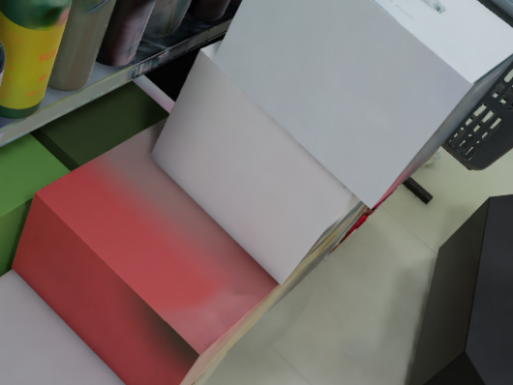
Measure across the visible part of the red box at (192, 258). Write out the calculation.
Real size ≈ 33.1 cm
Opposite edges: (95, 158), (255, 323)
Size in pixels = √((255 - 95)² + (323 - 158)²) = 230 px
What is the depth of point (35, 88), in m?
0.94
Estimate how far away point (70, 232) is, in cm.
106.6
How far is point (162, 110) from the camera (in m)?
1.36
